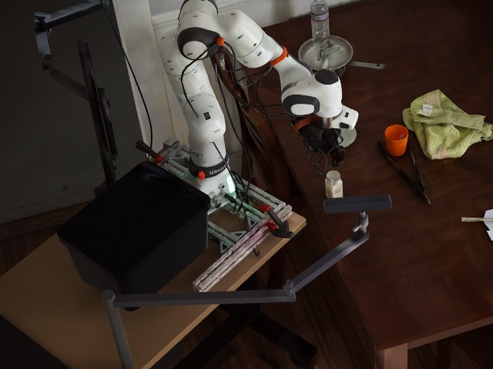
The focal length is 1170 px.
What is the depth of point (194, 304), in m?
3.089
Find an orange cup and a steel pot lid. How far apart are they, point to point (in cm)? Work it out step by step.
Orange cup: pixel (392, 140), depth ≈ 378.2 cm
Steel pot lid: pixel (337, 51), depth ≈ 410.7 cm
Gap in the image plane ≈ 36.0 cm
Depth gap = 410.7 - 378.2 = 32.5 cm
Total distance = √(gap in the image plane² + depth gap²) = √(36.0² + 32.5²) = 48.5 cm
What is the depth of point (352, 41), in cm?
427.5
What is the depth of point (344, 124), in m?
3.484
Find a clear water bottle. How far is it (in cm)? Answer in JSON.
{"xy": [320, 19], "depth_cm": 419.9}
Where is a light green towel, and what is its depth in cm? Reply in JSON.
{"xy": [444, 132], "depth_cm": 383.5}
